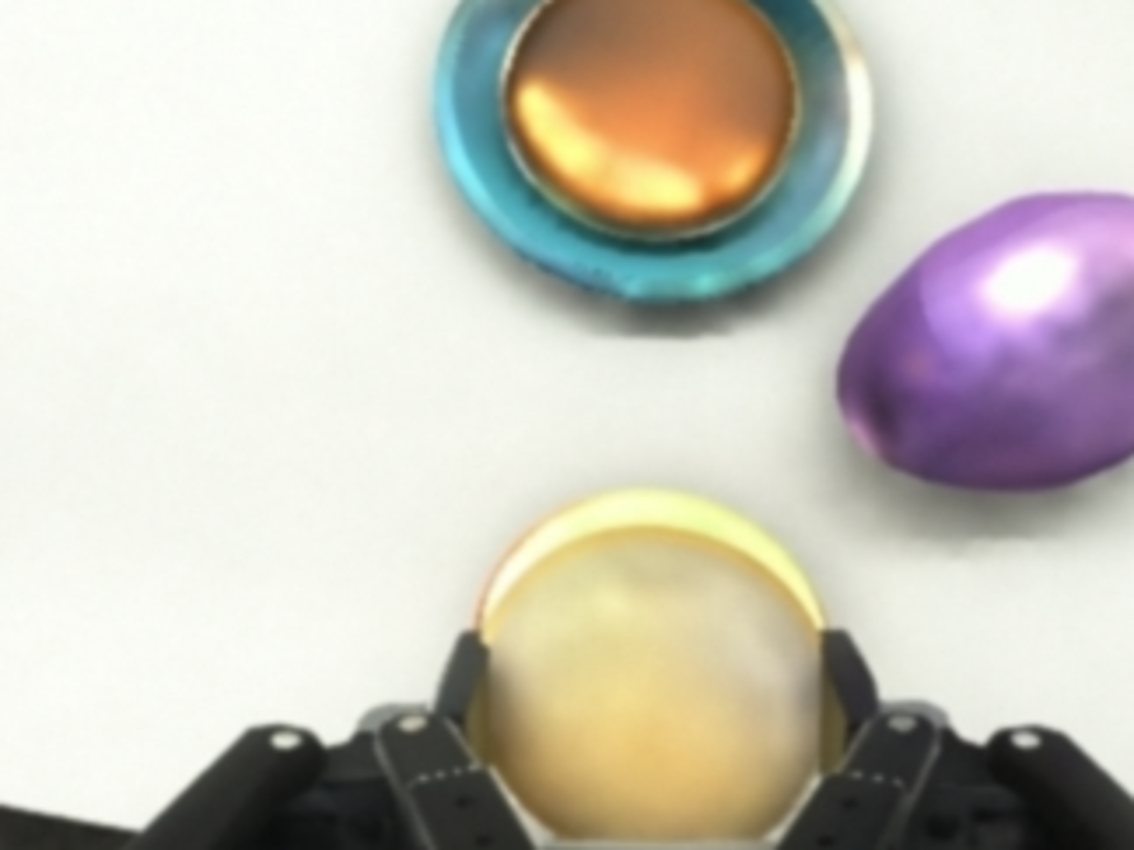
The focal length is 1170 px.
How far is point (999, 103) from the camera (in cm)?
27.6
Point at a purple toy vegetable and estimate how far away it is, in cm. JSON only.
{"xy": [988, 323], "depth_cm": 20.9}
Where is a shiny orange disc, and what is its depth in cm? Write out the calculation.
Pixel: (698, 68)
Opposite edges: (500, 103), (800, 103)
Size in pixels = 800 - 500 = 300 px
Actual size: about 6.8 cm
Distance = focal length * actual size / size in pixels = 1170 * 6.8 / 300 = 26.5 cm
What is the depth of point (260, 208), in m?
0.273
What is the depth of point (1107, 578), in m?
0.261
